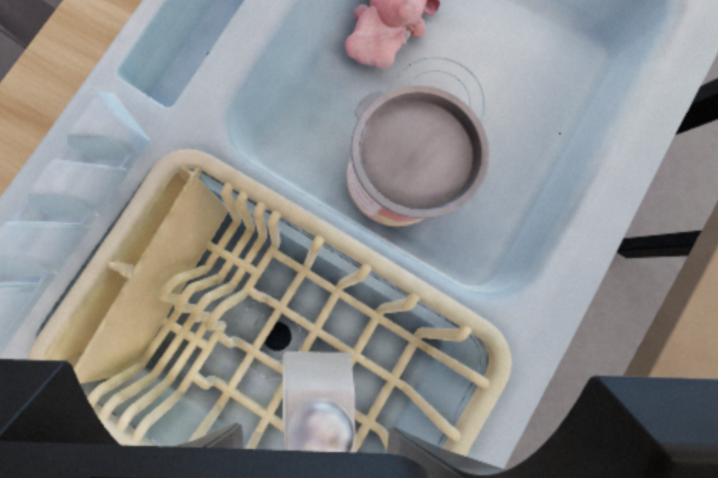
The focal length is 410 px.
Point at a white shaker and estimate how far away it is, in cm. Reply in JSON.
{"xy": [316, 397], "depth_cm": 17.4}
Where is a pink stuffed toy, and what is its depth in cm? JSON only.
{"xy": [391, 5], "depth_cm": 23.1}
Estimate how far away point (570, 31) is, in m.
0.266
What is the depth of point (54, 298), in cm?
19.0
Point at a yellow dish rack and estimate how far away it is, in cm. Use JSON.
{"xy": [162, 258], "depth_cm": 19.8}
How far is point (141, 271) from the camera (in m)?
0.189
